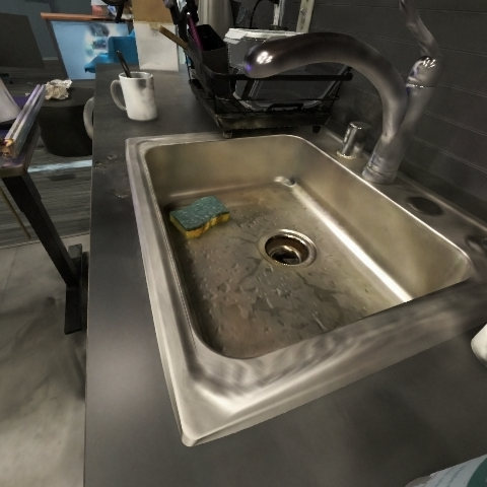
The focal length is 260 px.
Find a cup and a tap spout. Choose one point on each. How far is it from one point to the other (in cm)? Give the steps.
Cup: at (137, 95), depth ≈ 59.3 cm
Tap spout: at (334, 43), depth ≈ 31.5 cm
Difference in the image plane ≈ 35.2 cm
Depth difference = 59.3 - 31.5 = 27.8 cm
Distance = √(difference in the image plane² + depth difference²) = √(35.2² + 27.8²) = 44.9 cm
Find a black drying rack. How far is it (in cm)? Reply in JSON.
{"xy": [254, 118], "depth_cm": 54.5}
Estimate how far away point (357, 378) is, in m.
0.22
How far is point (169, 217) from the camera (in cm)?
57.4
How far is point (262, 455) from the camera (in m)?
0.18
